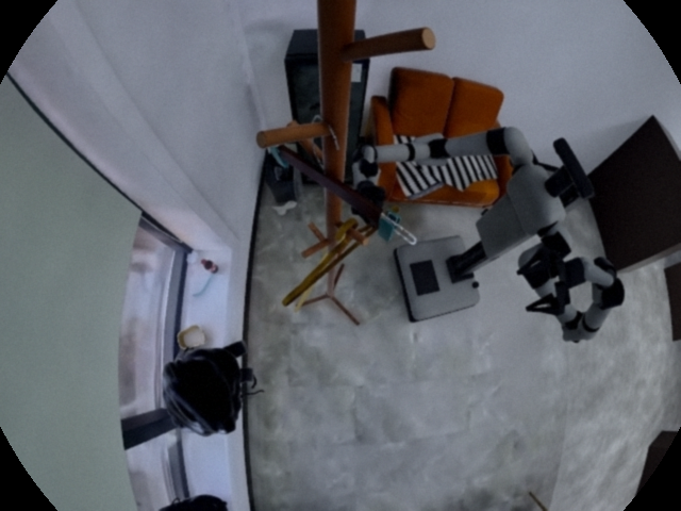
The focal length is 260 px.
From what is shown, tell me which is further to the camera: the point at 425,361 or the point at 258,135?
the point at 425,361

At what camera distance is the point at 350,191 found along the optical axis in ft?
1.177

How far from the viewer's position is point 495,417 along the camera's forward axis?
1.384m

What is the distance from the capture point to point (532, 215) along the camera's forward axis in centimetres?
62.2

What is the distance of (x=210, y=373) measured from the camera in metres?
0.861

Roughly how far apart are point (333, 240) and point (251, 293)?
1174 millimetres

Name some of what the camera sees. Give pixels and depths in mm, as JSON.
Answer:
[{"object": "small tan container", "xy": [194, 335], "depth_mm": 1150}, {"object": "brown wooden coat stand", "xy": [330, 23], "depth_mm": 153}, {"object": "black backpack", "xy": [192, 406], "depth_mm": 789}, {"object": "dark wood trouser hanger", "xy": [278, 152], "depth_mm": 403}, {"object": "gold clothes hanger", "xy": [346, 226], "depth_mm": 514}]

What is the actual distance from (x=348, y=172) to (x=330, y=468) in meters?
1.989

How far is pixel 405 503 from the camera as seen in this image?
1.181 m

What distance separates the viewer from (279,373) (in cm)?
147.6

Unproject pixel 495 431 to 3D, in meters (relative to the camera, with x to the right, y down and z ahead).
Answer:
(1.106, 1.258, 1.348)

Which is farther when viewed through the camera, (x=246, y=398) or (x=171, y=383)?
(x=246, y=398)

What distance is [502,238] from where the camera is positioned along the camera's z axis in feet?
2.697

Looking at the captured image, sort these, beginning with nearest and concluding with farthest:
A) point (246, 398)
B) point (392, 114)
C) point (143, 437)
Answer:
point (143, 437)
point (246, 398)
point (392, 114)

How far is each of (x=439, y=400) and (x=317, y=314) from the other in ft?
3.242

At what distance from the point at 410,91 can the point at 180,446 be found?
7.943 ft

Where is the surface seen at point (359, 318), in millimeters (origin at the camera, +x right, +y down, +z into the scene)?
(116, 395, 1604)

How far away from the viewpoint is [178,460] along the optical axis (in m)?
0.876
